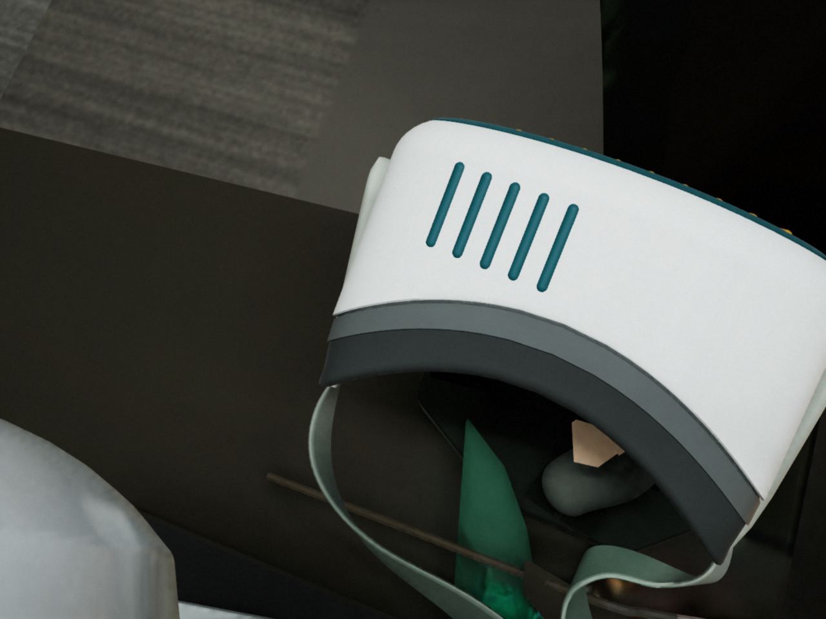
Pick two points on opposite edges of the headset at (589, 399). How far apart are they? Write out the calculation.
True size ≈ 17.8 cm
Opposite edges: (329, 333), (798, 453)
Apparent size = sqrt((798 - 329)^2 + (453 - 333)^2) = 484 px
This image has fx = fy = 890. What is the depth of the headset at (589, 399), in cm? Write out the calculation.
Distance = focal length * true size / apparent size = 890 * 17.8 / 484 = 32.7 cm
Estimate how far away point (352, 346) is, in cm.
34.7
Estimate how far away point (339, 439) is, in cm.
53.9
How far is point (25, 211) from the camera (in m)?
0.617
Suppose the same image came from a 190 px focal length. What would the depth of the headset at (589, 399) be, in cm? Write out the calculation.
Distance = focal length * true size / apparent size = 190 * 17.8 / 484 = 7.0 cm
